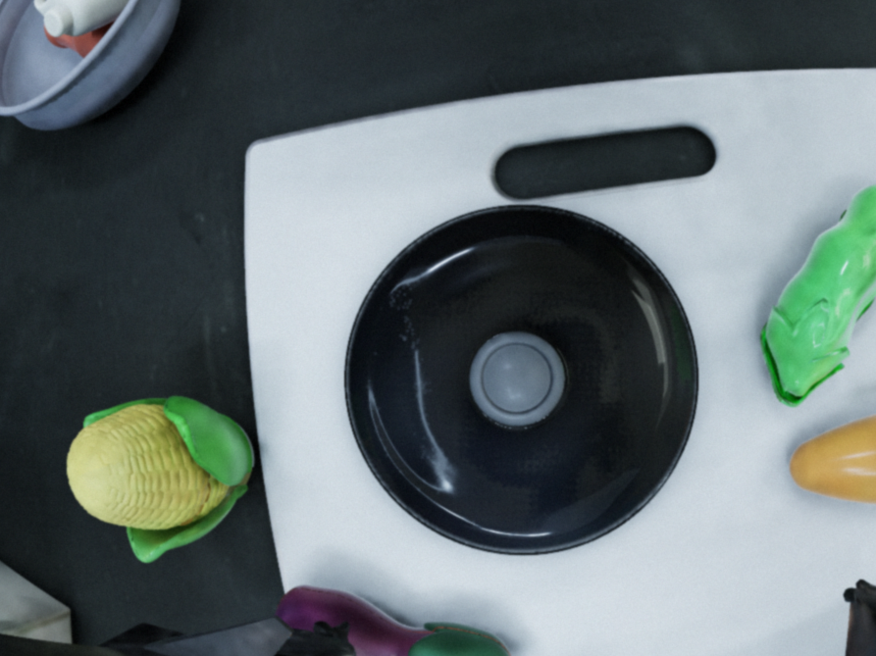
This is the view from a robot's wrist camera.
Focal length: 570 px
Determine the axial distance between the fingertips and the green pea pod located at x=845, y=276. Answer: 0.095 metres.
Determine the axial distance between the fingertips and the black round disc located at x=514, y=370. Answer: 0.098 metres.
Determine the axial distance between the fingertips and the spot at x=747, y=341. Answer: 0.125 metres.
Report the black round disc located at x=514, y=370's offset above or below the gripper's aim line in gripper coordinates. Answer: Up: 0.029 metres.
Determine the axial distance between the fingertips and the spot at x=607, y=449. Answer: 0.111 metres.
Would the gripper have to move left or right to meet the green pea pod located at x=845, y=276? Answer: Right.
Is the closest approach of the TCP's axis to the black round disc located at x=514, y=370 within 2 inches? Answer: Yes.
